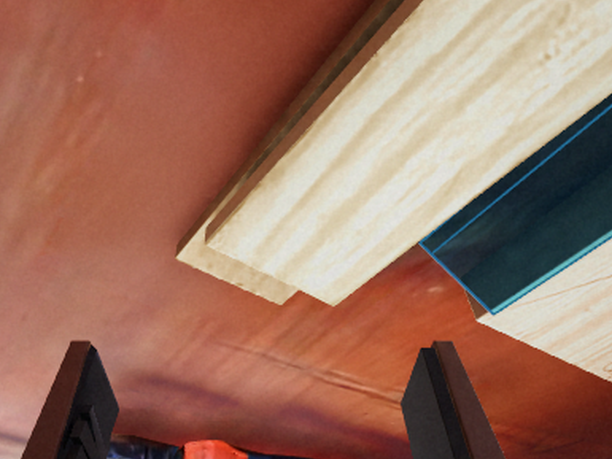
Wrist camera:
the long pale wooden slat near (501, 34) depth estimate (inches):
4.1
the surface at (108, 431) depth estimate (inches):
4.7
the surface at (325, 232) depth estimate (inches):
5.4
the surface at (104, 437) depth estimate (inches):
4.5
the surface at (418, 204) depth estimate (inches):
5.2
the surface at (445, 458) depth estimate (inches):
4.1
